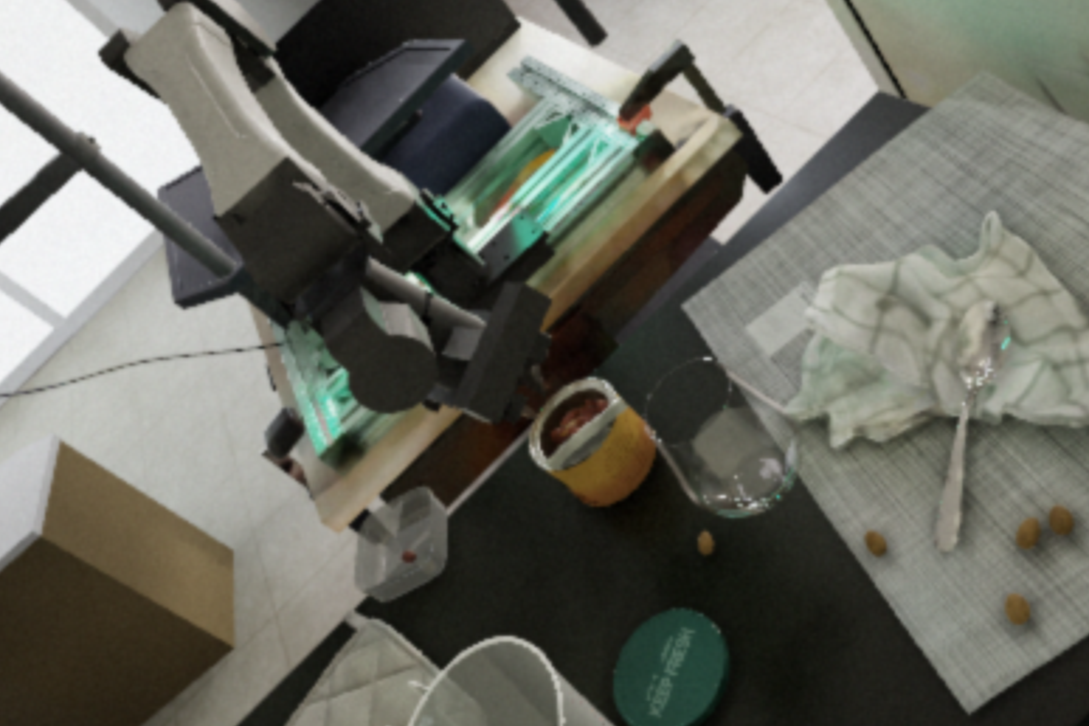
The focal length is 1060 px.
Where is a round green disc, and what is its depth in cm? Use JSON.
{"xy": [668, 645], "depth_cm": 73.1}
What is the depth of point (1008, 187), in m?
0.81
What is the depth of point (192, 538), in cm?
252.3
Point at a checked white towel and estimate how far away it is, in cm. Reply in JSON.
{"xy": [907, 310], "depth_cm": 74.2}
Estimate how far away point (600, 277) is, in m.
1.15
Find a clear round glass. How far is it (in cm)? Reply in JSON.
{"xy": [741, 448], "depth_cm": 70.1}
